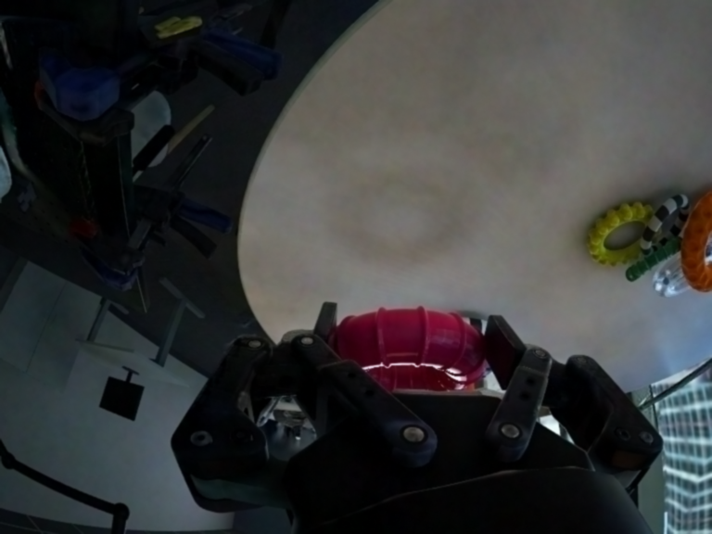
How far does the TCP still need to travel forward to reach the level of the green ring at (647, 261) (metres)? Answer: 0.04 metres more.
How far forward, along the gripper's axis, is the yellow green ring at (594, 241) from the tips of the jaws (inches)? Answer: That'd be 2 inches.
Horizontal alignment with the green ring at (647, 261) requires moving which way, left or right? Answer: The green ring at (647, 261)? right.
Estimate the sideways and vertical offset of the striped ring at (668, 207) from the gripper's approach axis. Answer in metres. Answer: Shift 0.19 metres right and 0.07 metres up.
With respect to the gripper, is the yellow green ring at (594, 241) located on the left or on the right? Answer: Right!
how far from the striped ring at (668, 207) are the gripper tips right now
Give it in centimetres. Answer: About 20 centimetres straight-line.
